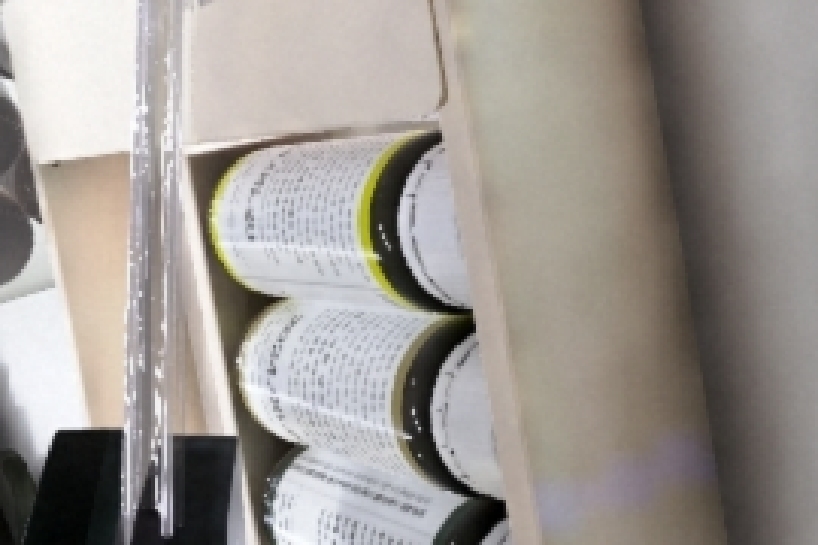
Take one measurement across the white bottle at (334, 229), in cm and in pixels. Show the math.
Real size ≈ 2.3 cm
Endpoints: (325, 142), (343, 302)
Size in pixels = √((343 - 325)² + (302 - 142)²) = 161 px
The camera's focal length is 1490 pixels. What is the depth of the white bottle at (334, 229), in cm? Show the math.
Depth = focal length · real size / size in pixels = 1490 · 2.3 / 161 = 21.3 cm
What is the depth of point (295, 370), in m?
0.216
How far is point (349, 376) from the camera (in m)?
0.200
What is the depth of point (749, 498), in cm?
16.9
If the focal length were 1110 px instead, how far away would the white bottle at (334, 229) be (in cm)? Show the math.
Depth = focal length · real size / size in pixels = 1110 · 2.3 / 161 = 15.9 cm
